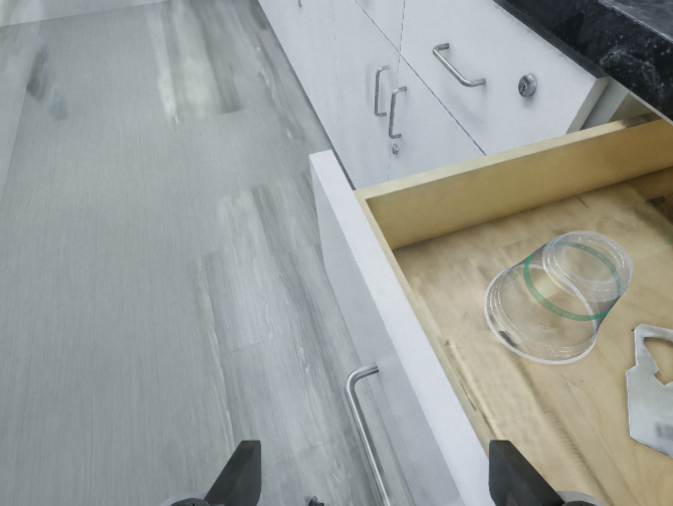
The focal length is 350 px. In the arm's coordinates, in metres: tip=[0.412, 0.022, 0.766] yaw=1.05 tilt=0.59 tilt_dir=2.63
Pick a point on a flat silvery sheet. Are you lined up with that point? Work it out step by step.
Flat silvery sheet: pixel (663, 425)
Where the gripper would land: (360, 489)
Gap right in the picture ≈ 0.221 m
Gap up in the picture ≈ 0.028 m
Picture right, in the arm's axes = (cos(yaw), sin(yaw)) = (cos(1.05), sin(1.05)) = (0.498, 0.867)
Picture up, in the arm's axes = (-sin(yaw), cos(yaw)) = (-0.867, 0.498)
Move = gap right × picture right + gap up × picture up = 0.221 × (0.498, 0.867) + 0.028 × (-0.867, 0.498) = (0.086, 0.206) m
Goal = tip + move = (0.412, 0.022) + (0.086, 0.206) = (0.498, 0.228) m
Length of the move = √(0.086² + 0.206²) = 0.223 m
Lined up (within 0.02 m)? 0.223 ≥ 0.02, so no
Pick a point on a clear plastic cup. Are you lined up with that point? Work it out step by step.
Clear plastic cup: pixel (522, 298)
Where the gripper would land: (360, 489)
Gap right in the picture ≈ 0.125 m
Gap up in the picture ≈ 0.116 m
Picture right, in the arm's axes = (cos(yaw), sin(yaw)) = (cos(1.05), sin(1.05)) = (0.498, 0.867)
Picture up, in the arm's axes = (-sin(yaw), cos(yaw)) = (-0.867, 0.498)
Move = gap right × picture right + gap up × picture up = 0.125 × (0.498, 0.867) + 0.116 × (-0.867, 0.498) = (-0.038, 0.166) m
Goal = tip + move = (0.412, 0.022) + (-0.038, 0.166) = (0.374, 0.188) m
Length of the move = √((-0.038)² + 0.166²) = 0.170 m
Lined up (within 0.02 m)? 0.170 ≥ 0.02, so no
